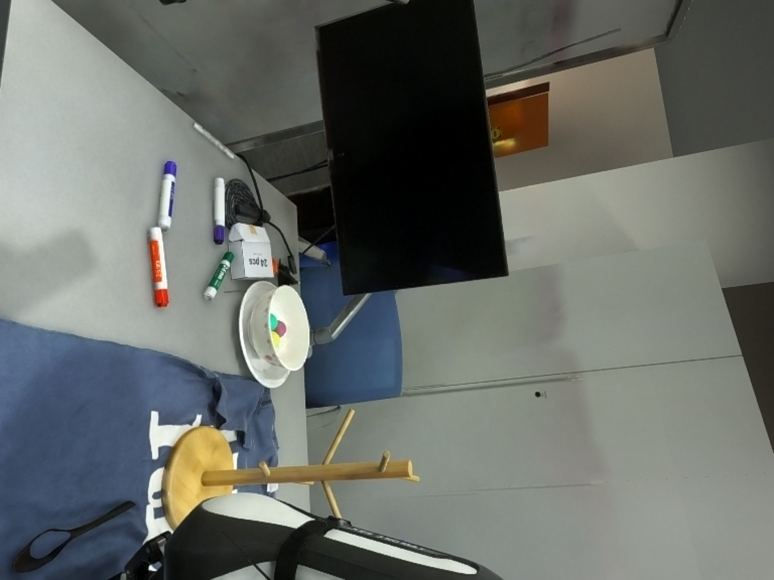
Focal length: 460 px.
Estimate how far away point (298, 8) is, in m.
1.31
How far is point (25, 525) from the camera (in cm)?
47.9
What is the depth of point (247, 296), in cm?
91.4
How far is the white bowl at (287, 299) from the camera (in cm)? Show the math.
Actual span ≈ 16.9 cm
Opposite edges: (279, 287), (279, 368)
Span in pixels = 368 - 287 = 81 px
Depth = focal length * actual span / span in pixels = 460 * 16.9 / 81 = 96.0 cm
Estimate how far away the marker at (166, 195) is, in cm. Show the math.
Actual span ≈ 9.7 cm
Opposite edges: (163, 231), (169, 174)
Span in pixels = sqrt((169 - 163)^2 + (231 - 174)^2) = 57 px
Depth = focal length * actual span / span in pixels = 460 * 9.7 / 57 = 78.3 cm
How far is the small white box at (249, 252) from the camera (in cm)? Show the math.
Actual span ≈ 11.4 cm
Opposite edges: (246, 224), (252, 279)
Span in pixels = sqrt((252 - 246)^2 + (279 - 224)^2) = 55 px
Depth = focal length * actual span / span in pixels = 460 * 11.4 / 55 = 95.3 cm
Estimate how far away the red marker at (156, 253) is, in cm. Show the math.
Actual span ≈ 9.5 cm
Opposite edges: (154, 227), (160, 288)
Span in pixels = sqrt((160 - 154)^2 + (288 - 227)^2) = 61 px
Depth = focal length * actual span / span in pixels = 460 * 9.5 / 61 = 71.6 cm
